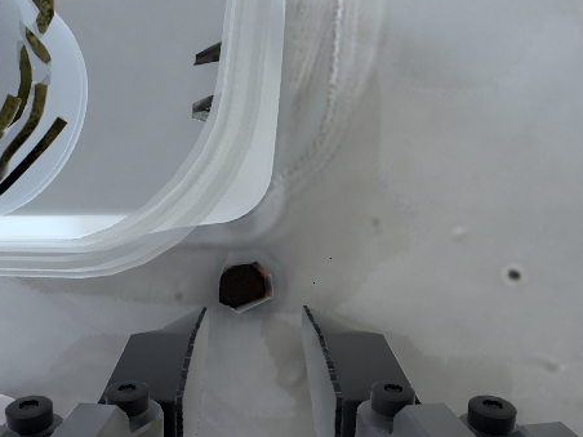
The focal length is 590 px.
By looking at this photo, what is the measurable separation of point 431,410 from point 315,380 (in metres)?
0.049

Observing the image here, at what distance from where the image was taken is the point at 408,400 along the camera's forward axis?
84 millimetres

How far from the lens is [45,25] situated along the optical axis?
0.169 m

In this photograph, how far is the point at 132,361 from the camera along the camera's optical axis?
103 millimetres

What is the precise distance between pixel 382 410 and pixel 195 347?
0.043 metres

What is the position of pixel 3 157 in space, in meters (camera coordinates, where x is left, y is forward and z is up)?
(0.077, 0.154, 0.016)

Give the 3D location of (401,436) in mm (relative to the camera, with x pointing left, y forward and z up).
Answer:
(-14, 76, -28)

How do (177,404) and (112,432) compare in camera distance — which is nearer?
(112,432)

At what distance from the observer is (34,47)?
163mm

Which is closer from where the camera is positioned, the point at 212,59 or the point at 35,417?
the point at 35,417

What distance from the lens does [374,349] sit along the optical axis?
0.364 ft

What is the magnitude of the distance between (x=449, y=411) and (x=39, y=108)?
5.07 inches

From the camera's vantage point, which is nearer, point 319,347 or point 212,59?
point 319,347

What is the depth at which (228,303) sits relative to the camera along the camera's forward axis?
17.0 centimetres

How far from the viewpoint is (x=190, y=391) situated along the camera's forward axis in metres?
0.103

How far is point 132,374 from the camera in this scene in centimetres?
9.8

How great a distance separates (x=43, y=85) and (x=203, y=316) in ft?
0.246

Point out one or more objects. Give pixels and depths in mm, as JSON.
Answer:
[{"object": "dark brown chunk", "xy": [256, 280], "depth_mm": 170}]
